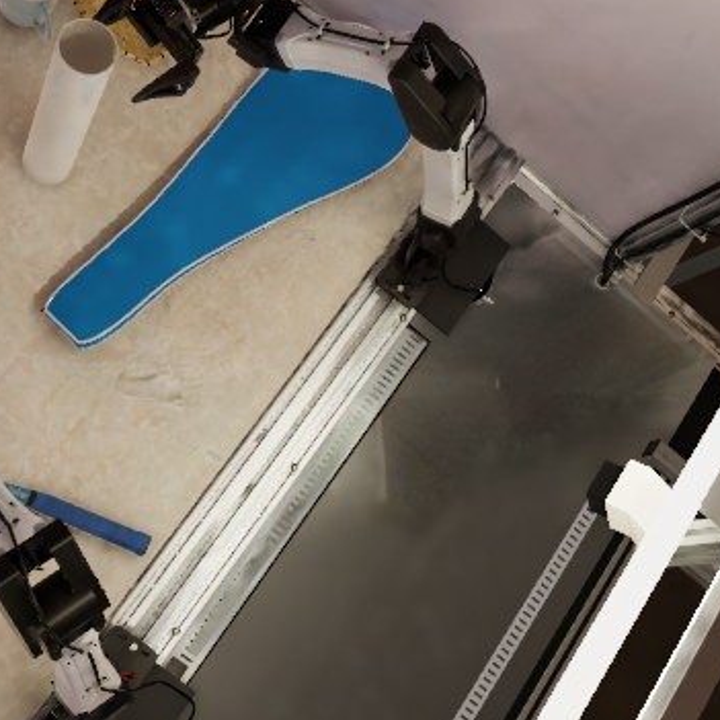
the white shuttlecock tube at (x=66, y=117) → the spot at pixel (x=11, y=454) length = 1.5 feet
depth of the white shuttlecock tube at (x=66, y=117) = 5.1 feet
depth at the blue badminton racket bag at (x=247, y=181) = 6.1 feet
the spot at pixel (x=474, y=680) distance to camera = 6.1 feet
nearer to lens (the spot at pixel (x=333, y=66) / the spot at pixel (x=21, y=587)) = the spot at pixel (x=21, y=587)
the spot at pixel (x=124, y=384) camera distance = 5.8 feet
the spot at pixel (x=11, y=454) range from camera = 5.6 feet
